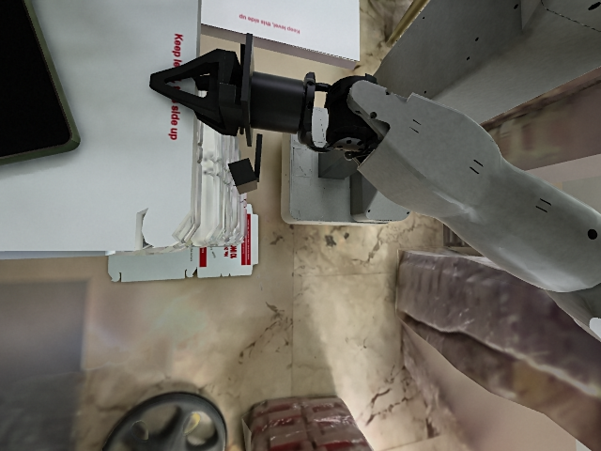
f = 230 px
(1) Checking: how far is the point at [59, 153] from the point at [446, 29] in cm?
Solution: around 53.0 cm
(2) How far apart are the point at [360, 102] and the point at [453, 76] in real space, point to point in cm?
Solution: around 22.4 cm
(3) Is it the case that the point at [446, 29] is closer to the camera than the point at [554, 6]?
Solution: no
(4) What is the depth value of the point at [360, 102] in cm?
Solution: around 22.9 cm
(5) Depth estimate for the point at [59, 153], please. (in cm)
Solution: around 21.1 cm
